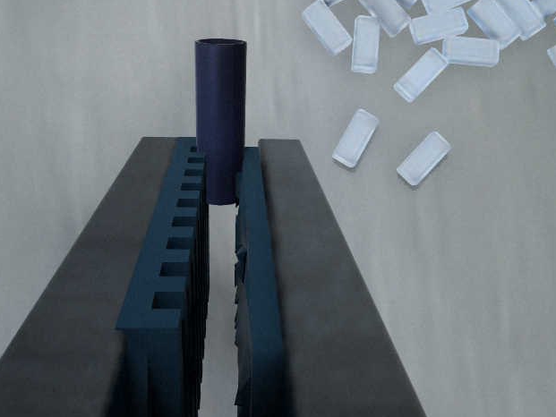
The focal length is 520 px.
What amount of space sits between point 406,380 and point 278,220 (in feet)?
0.07

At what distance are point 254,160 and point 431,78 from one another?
7.2 cm

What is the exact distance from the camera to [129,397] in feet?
0.11

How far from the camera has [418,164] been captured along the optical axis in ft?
0.39

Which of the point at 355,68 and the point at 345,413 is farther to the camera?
the point at 355,68

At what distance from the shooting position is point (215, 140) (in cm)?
6.3

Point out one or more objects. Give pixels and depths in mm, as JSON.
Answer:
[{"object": "dark navy sleeve", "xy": [223, 62], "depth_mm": 59}]

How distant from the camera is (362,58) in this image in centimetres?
11.9

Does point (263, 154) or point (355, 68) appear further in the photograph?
point (355, 68)

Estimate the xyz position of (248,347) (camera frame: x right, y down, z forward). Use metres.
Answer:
(-0.002, 0.009, 0.036)

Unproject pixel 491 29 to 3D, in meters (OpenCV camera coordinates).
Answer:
(0.050, -0.042, 0.122)

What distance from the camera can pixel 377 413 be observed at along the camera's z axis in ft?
0.09

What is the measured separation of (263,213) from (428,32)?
8.9cm

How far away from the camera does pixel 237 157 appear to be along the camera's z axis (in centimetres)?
6.5

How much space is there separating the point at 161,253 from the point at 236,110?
0.03 metres

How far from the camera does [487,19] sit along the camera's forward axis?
4.81 inches

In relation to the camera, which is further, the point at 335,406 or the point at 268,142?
the point at 268,142

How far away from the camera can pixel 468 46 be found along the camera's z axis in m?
0.12
